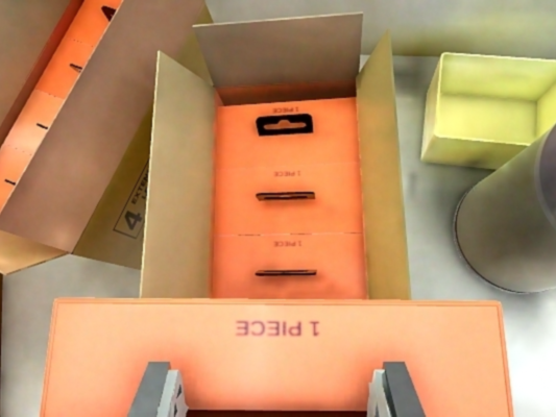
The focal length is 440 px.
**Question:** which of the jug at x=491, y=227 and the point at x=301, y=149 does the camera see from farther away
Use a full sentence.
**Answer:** Comparing the point at x=301, y=149 and the jug at x=491, y=227, the more distant object is the jug at x=491, y=227.

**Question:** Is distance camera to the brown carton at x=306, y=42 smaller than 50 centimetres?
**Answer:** yes

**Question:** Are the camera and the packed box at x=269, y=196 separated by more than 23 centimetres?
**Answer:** yes

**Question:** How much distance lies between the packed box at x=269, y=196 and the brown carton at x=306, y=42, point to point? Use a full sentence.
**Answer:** The Euclidean distance from the packed box at x=269, y=196 to the brown carton at x=306, y=42 measures 10.7 centimetres.

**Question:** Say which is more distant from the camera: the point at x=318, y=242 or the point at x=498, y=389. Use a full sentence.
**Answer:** Between the point at x=318, y=242 and the point at x=498, y=389, the greater distance from the camera belongs to the point at x=318, y=242.

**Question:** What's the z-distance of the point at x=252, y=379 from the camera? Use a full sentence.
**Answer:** Along the camera's viewing axis, the point at x=252, y=379 is 10.5 centimetres out.

